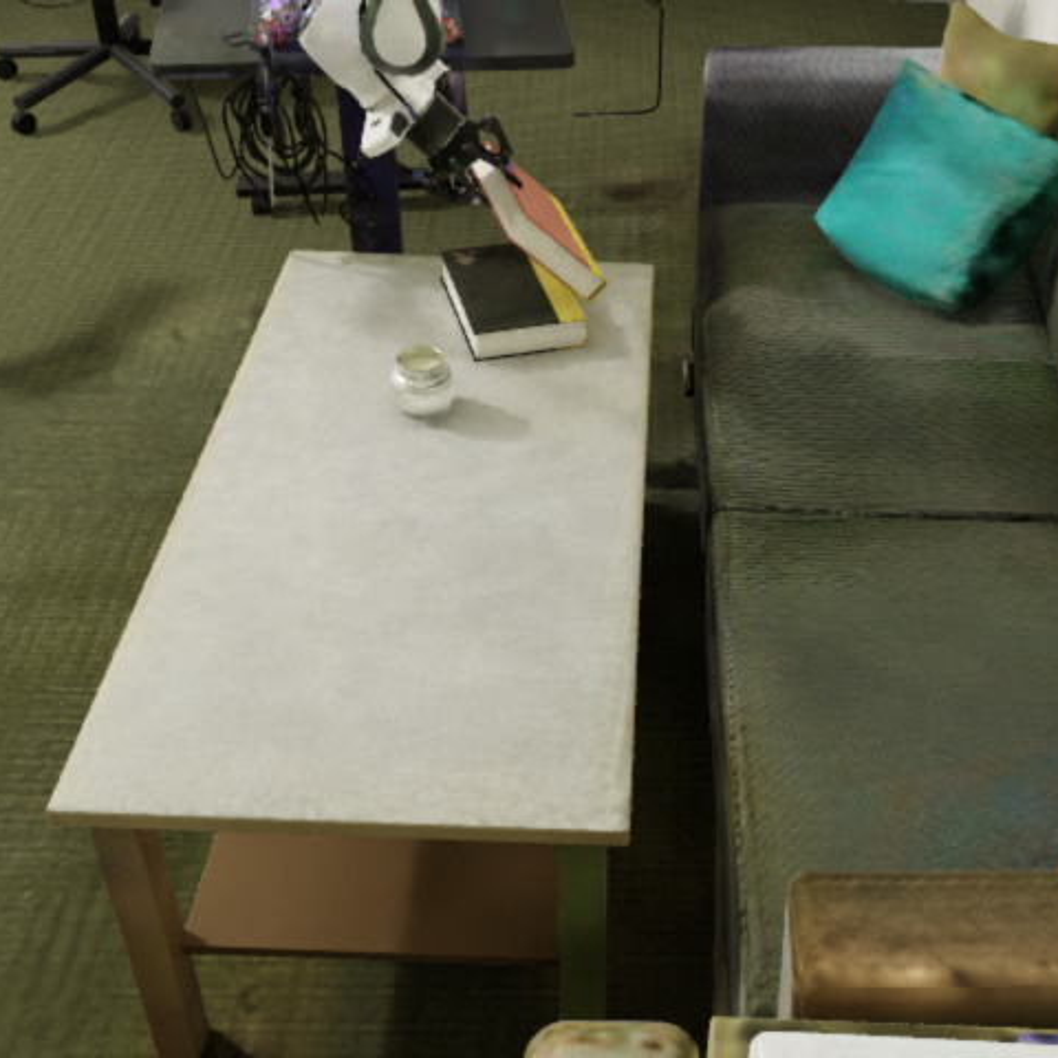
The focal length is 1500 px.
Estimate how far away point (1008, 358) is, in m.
2.162
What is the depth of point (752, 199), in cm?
258.4
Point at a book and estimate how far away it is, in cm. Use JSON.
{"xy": [494, 305], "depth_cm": 209.7}
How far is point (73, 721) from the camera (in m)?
2.121
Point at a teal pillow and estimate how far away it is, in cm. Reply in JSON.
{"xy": [940, 155], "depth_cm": 220.7}
